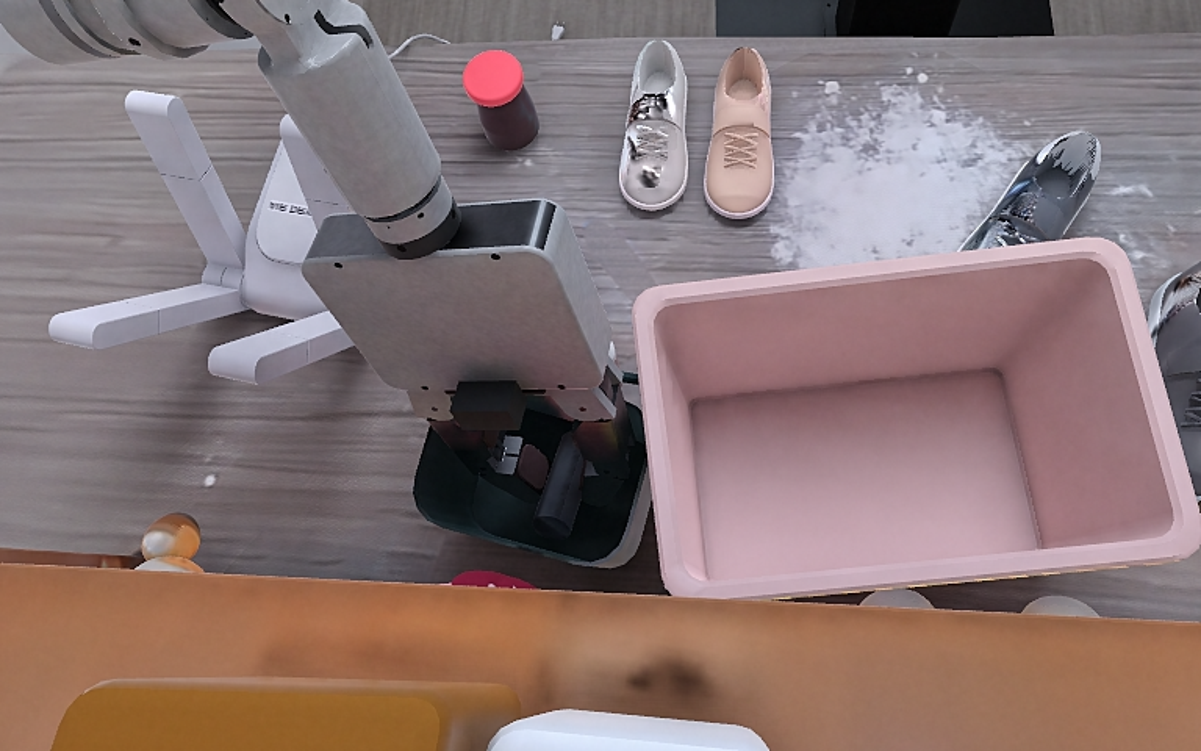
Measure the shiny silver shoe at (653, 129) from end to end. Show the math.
Real size: about 15.9 cm
Edge pixels: (653, 40), (653, 209)
Size in pixels = 209 - 40 = 169 px
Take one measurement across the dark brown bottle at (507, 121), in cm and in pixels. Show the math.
Real size: about 5.4 cm
Edge pixels: (484, 132), (536, 109)
Size in pixels = sqrt((536 - 484)^2 + (132 - 109)^2) = 57 px
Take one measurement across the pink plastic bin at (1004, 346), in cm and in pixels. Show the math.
Real size: about 32.2 cm
Edge pixels: (647, 454), (1166, 395)
Size in pixels = sqrt((1166 - 647)^2 + (454 - 395)^2) = 522 px
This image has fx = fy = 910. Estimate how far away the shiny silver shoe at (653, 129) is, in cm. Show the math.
Depth = focal length * real size / size in pixels = 910 * 15.9 / 169 = 85.6 cm
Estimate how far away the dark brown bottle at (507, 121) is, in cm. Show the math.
Depth = focal length * real size / size in pixels = 910 * 5.4 / 57 = 86.2 cm
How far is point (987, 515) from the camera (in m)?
0.734
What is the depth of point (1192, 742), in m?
0.319
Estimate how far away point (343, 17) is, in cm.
40.9
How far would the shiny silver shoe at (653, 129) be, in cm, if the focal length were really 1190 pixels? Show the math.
Depth = focal length * real size / size in pixels = 1190 * 15.9 / 169 = 112.0 cm
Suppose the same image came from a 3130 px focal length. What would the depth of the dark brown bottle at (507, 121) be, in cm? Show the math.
Depth = focal length * real size / size in pixels = 3130 * 5.4 / 57 = 296.5 cm
